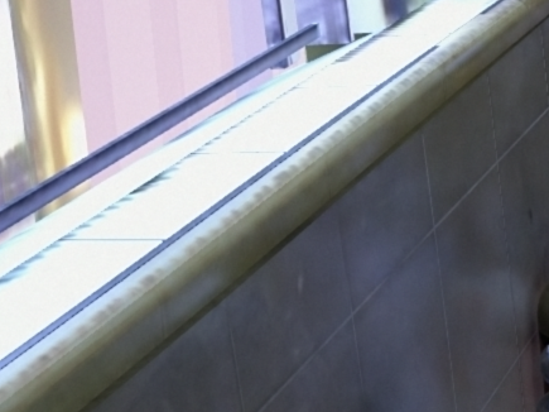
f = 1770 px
<question>As seen in the photo, which lies farther from the camera: the point at (225, 200) or the point at (481, 128)? Answer in JSON.</question>
<answer>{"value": "point at (481, 128)"}</answer>
<question>As seen in the photo, which lies farther from the camera: the point at (162, 211) or the point at (449, 247)? Answer in JSON.</question>
<answer>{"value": "point at (449, 247)"}</answer>
<question>As seen in the photo, which lies farther from the camera: the point at (413, 156) or the point at (9, 387)? Answer in JSON.</question>
<answer>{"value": "point at (413, 156)"}</answer>
